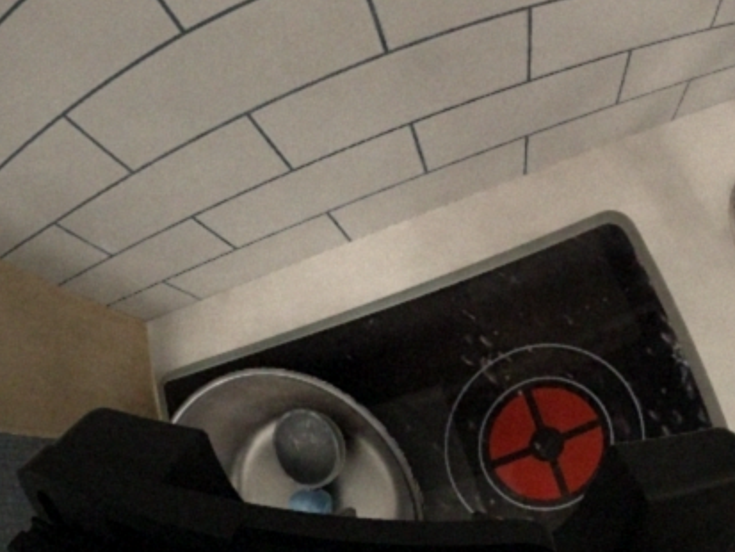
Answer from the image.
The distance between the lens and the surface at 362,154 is 7 inches.
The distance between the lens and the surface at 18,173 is 5 inches.
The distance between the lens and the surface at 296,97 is 5 inches.
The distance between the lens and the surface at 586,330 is 7 inches.
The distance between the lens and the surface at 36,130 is 4 inches.
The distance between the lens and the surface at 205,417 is 7 inches.
